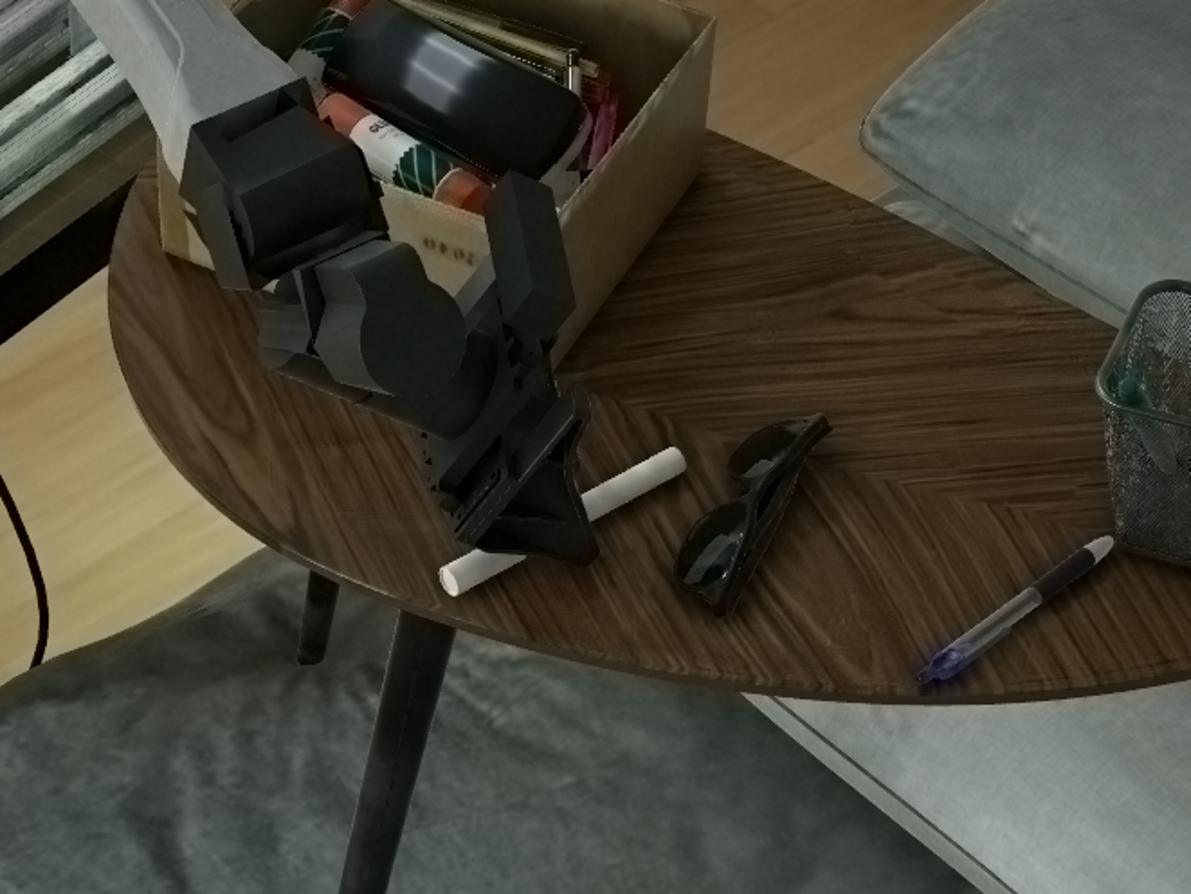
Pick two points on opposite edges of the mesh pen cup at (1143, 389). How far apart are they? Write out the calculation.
True size ≈ 13.5 cm
Endpoints: (1143, 288), (1143, 555)
Size in pixels = 555 - 288 = 267 px
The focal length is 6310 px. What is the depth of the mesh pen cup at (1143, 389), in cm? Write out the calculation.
Depth = focal length * true size / size in pixels = 6310 * 13.5 / 267 = 319.0 cm
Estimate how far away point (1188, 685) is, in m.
3.533
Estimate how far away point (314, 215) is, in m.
3.040
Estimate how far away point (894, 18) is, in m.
4.954
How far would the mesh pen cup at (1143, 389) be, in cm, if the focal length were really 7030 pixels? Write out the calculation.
Depth = focal length * true size / size in pixels = 7030 * 13.5 / 267 = 355.4 cm
